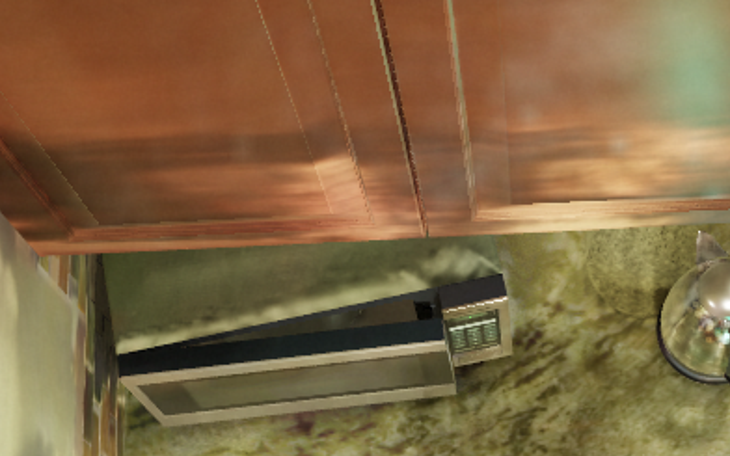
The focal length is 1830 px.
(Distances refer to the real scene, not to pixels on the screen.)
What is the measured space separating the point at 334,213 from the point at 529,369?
25.61 inches

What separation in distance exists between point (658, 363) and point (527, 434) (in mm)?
211

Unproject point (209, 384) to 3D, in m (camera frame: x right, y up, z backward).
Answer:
(-0.207, -0.208, -2.420)

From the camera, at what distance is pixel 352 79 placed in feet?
5.546

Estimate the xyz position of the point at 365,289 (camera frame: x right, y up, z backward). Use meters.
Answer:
(0.001, -0.079, -2.353)

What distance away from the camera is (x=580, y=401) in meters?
2.591

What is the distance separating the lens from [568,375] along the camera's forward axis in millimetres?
2605

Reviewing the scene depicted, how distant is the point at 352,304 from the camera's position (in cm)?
234.8

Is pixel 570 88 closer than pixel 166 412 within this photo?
Yes

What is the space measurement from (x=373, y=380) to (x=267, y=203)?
531 millimetres

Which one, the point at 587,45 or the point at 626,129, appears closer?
the point at 587,45

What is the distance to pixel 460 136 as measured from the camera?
1.835m

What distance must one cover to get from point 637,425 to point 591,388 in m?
0.083

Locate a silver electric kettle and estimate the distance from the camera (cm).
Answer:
(714, 326), 239.8 cm

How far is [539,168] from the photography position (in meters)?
1.932

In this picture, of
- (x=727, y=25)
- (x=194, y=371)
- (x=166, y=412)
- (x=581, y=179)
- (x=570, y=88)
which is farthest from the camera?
(x=166, y=412)

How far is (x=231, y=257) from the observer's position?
238.4 centimetres

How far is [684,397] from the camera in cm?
257.9
